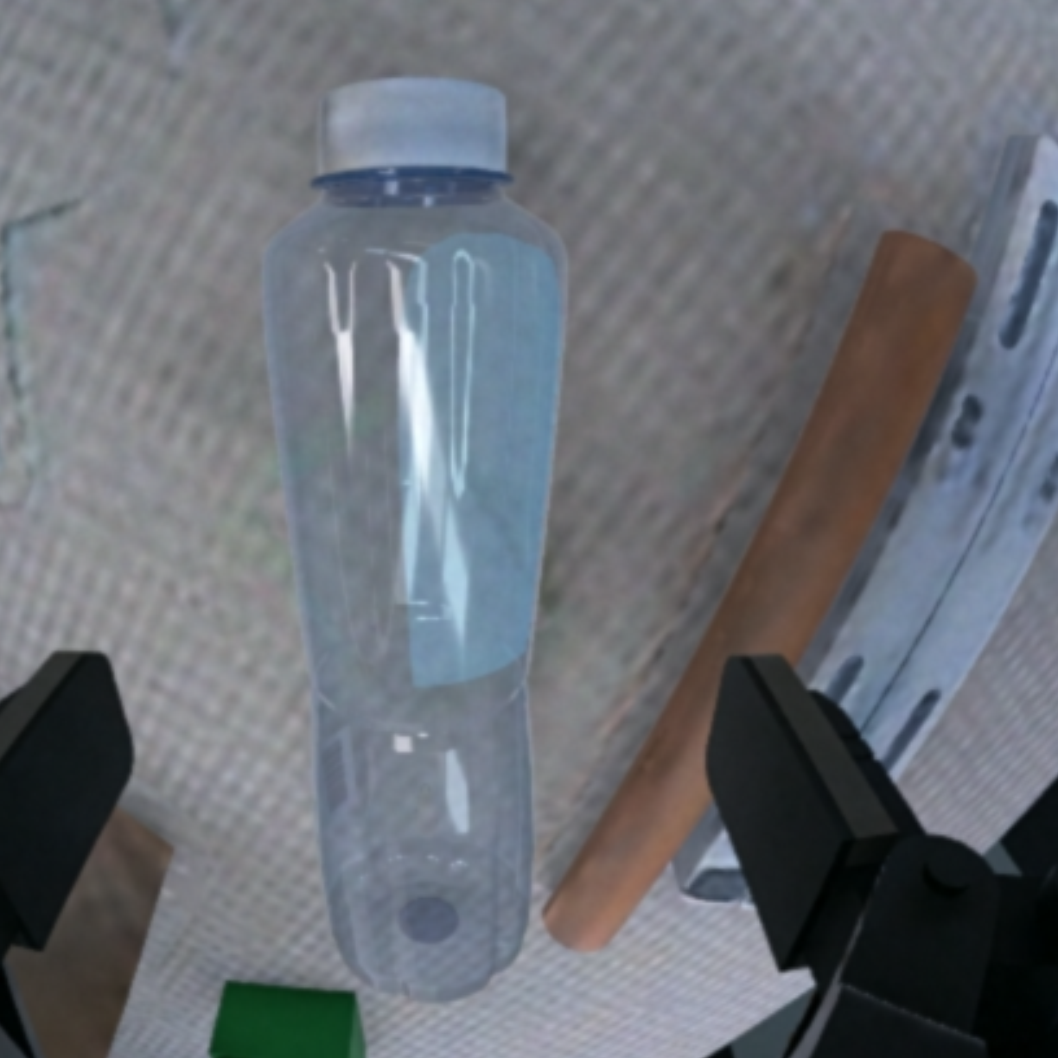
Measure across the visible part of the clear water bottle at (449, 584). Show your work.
Actual size ≈ 4.9 cm
Edge pixels: (296, 584), (539, 584)
Apparent size = 539 - 296 = 243 px
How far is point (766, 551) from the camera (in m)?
0.174
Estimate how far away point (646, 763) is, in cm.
20.5
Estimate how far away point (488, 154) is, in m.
0.114
